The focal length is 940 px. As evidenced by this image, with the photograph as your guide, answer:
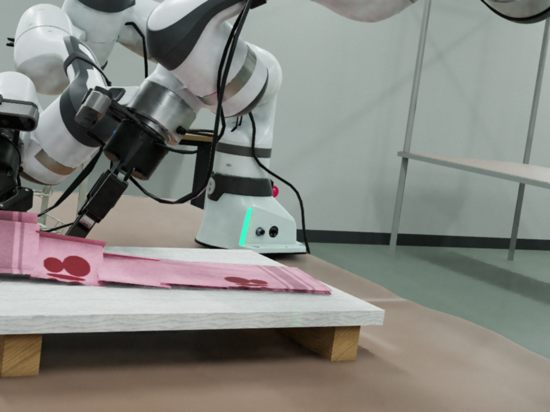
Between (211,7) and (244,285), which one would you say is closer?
(211,7)

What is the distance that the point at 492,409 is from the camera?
1.11 m

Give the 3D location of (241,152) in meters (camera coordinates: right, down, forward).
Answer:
(-0.064, -0.103, 1.811)

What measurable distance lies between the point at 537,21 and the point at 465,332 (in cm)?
52.6

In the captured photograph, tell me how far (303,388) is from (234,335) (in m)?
0.21

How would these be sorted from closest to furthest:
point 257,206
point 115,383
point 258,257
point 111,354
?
point 115,383, point 111,354, point 258,257, point 257,206

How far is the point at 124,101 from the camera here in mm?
1281

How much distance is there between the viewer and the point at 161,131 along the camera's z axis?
1270 millimetres

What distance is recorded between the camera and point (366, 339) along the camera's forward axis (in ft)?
4.37

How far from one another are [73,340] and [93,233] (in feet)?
2.43

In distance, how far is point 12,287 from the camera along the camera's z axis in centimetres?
108.2

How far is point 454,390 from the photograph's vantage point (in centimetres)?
116.6

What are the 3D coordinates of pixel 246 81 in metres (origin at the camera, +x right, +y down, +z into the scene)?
(-0.036, -0.160, 1.215)

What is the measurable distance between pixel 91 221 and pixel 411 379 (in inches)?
18.04

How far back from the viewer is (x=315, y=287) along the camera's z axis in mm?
1265

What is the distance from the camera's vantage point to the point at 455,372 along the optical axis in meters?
1.25

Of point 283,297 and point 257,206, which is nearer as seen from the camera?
point 283,297
